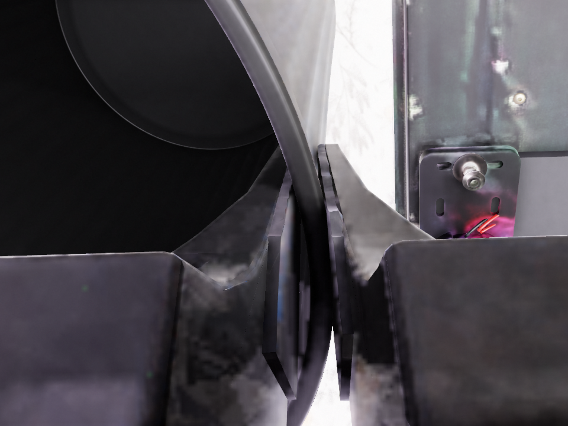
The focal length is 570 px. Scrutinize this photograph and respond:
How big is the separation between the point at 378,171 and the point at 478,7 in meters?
0.138

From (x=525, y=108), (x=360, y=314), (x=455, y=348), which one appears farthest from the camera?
(x=525, y=108)

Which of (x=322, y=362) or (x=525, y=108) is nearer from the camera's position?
(x=322, y=362)

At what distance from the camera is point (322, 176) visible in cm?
12.2

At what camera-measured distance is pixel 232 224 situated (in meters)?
0.096

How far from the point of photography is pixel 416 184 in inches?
17.44

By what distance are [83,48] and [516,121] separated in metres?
0.305

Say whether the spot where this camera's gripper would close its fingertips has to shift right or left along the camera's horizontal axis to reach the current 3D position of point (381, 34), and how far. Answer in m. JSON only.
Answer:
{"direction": "right", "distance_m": 0.060}

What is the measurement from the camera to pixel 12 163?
32.8cm

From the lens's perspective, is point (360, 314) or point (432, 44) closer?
point (360, 314)

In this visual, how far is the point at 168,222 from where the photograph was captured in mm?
340

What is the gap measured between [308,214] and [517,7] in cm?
31.8

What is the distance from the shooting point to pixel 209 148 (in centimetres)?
41.5

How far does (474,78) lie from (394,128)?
7.1 cm

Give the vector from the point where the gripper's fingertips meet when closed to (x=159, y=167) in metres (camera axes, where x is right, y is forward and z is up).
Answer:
(-0.090, 0.247, 0.012)

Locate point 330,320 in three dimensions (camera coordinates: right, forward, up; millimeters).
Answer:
(10, 124, -23)

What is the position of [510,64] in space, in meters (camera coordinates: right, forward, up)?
(0.153, 0.379, 0.101)

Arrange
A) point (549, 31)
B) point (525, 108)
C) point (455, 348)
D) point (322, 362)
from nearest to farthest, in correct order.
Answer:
point (455, 348) < point (322, 362) < point (549, 31) < point (525, 108)

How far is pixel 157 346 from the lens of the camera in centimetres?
3.7

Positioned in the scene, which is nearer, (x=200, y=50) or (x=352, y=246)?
(x=352, y=246)

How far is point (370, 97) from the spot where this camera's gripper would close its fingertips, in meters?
0.282

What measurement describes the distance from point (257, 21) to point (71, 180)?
0.865ft

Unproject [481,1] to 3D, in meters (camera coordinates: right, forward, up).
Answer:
(0.129, 0.366, 0.138)

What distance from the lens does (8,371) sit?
3.7 centimetres

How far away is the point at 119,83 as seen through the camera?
1.313 ft

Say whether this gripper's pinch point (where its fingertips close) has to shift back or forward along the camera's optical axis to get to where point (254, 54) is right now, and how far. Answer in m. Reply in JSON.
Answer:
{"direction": "back", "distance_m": 0.048}

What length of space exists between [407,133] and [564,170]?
116 mm
